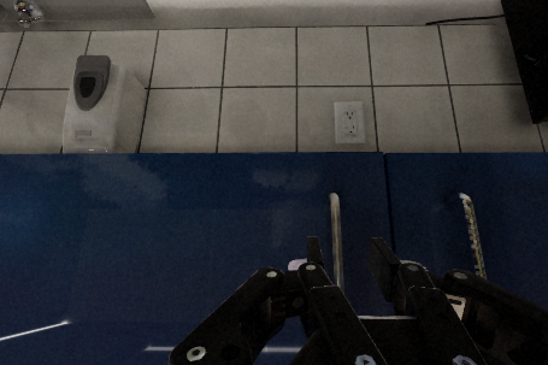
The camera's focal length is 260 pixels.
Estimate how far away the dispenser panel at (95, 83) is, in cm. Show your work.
Physical size ≈ 7.5 cm
Edge pixels: (73, 83), (108, 83)
Apparent size = 108 − 73 = 35 px
Distance = focal length × physical size ÷ apparent size = 260 × 7.5 ÷ 35 = 55.7 cm
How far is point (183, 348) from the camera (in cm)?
7.7
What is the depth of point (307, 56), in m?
0.72
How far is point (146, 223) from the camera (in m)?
0.24
